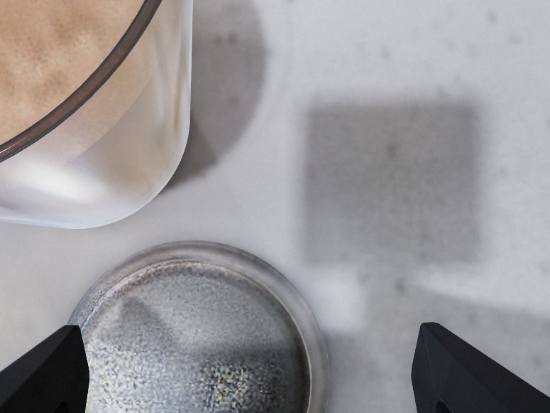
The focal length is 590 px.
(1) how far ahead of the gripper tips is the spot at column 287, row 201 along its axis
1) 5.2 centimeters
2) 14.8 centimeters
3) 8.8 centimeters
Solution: 1
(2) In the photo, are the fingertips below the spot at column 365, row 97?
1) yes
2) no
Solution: 1
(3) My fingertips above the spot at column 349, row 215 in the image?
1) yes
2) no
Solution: 2
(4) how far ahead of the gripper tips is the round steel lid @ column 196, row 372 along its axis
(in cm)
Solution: 1.4 centimeters
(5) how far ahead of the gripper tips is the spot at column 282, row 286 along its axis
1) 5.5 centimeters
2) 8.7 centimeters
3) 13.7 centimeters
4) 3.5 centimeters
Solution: 4
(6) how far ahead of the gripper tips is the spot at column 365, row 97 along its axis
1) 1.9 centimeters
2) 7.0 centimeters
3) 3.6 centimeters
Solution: 2
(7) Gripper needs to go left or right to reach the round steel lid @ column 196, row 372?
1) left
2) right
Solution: 1
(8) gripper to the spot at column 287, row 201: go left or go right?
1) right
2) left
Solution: 1
